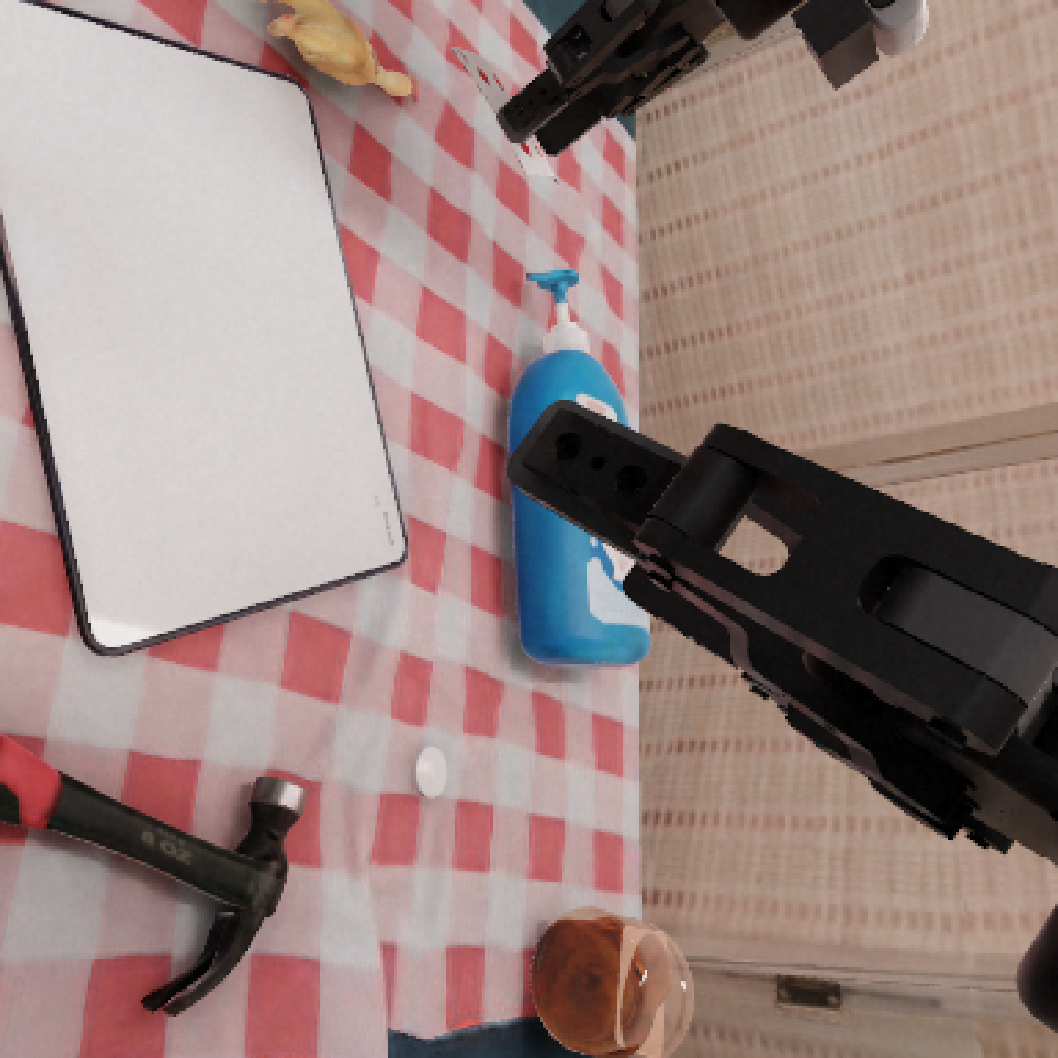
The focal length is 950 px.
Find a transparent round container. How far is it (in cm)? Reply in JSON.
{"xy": [585, 965], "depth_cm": 58.5}
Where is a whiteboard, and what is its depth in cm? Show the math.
Location: (183, 414)
Endpoints: (122, 25), (249, 613)
Size in pixels = sqrt((249 - 122)^2 + (613 - 25)^2) = 602 px
Physical size ≈ 30.7 cm
Depth = focal length * physical size / size in pixels = 950 * 30.7 / 602 = 48.4 cm
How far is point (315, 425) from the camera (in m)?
0.54
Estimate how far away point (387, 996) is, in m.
0.51
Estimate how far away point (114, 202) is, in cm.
46.3
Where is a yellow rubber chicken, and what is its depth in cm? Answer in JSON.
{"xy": [329, 34], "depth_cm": 57.3}
